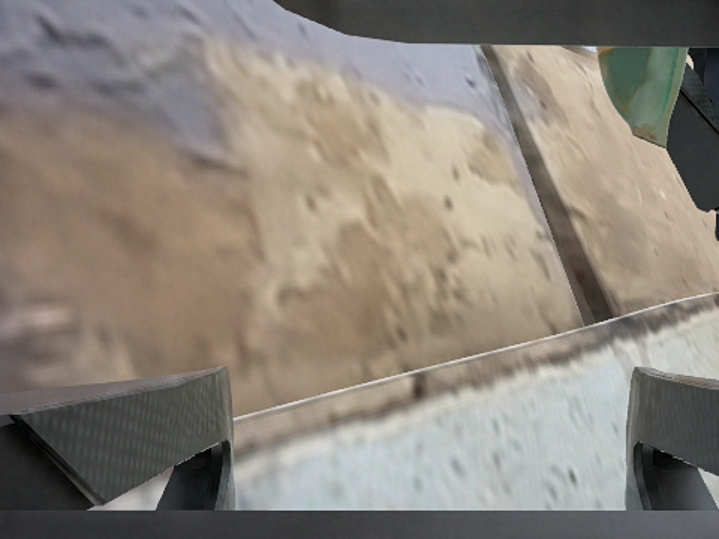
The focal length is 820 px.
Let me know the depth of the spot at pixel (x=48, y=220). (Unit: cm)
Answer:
25.0 centimeters.
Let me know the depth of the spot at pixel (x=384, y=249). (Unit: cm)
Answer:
34.6 centimeters.
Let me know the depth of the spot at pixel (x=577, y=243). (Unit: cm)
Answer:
46.8 centimeters.
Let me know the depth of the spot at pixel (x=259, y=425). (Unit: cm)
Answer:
25.9 centimeters.
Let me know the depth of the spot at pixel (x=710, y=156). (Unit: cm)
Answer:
21.9 centimeters.
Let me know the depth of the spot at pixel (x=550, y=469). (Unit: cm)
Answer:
34.4 centimeters.
